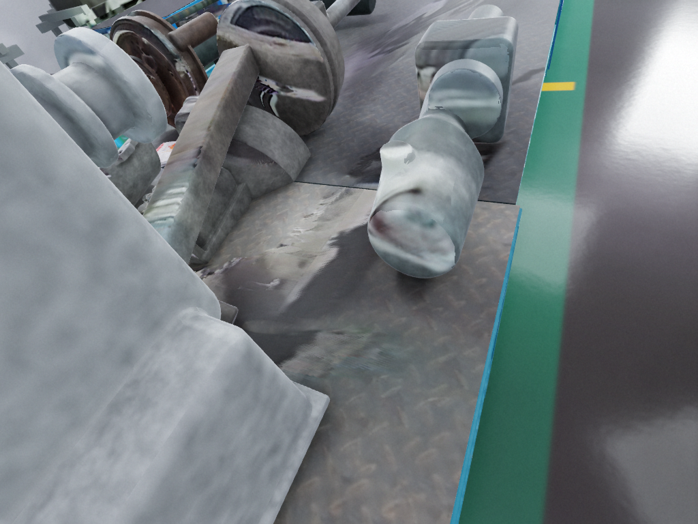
Depth to pixel (189,383), please.
A) 221 millimeters
B) 397 millimeters

A

how far between the grey metal component near (440,144) and pixel (467,396)
A) 287 millimeters
B) 182 millimeters

A

Where along the depth axis is the grey metal component near (440,144), counting from the camera?
A) 412 millimeters
B) 830 millimeters

A

Can you tell how much farther the camera is from pixel (281,363) than from pixel (337,502)?
A) 169 millimeters
B) 265 millimeters
C) 108 millimeters
D) 69 millimeters

C

does the camera sit more than 170 millimeters from pixel (467,396)
A) Yes
B) No

A

How far does pixel (660,514) lie from the point of view of this shot?
A) 1717 millimeters
B) 792 millimeters

B

Which has the larger depth value, pixel (189,233) or pixel (108,112)?
A) pixel (108,112)
B) pixel (189,233)

B

Pixel (189,383) to pixel (108,112), how far?
A) 161 millimeters
B) 281 millimeters

B

